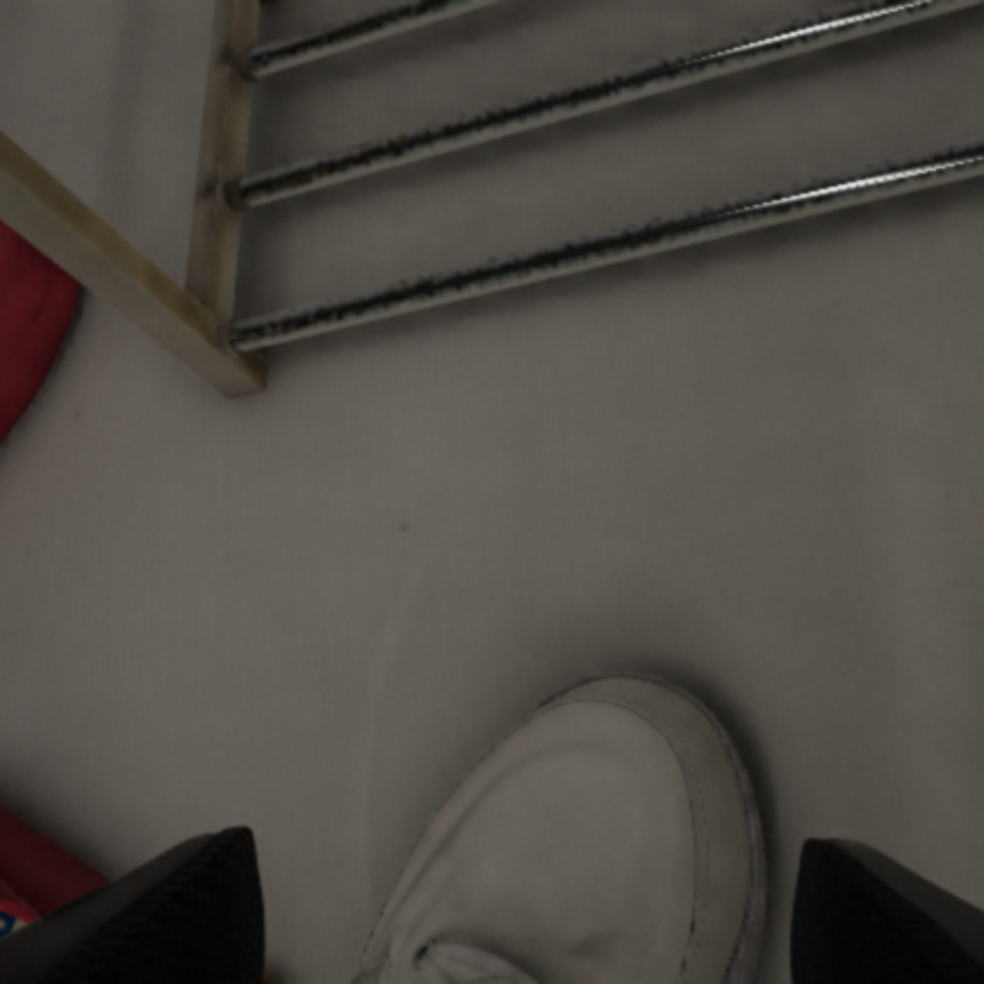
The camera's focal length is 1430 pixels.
Operator: For alignment with the point at (x=720, y=133), would you move the gripper left or right?
Robot: right
Operator: What distance is the point at (x=720, y=133) from the camera at?
Robot: around 453 mm
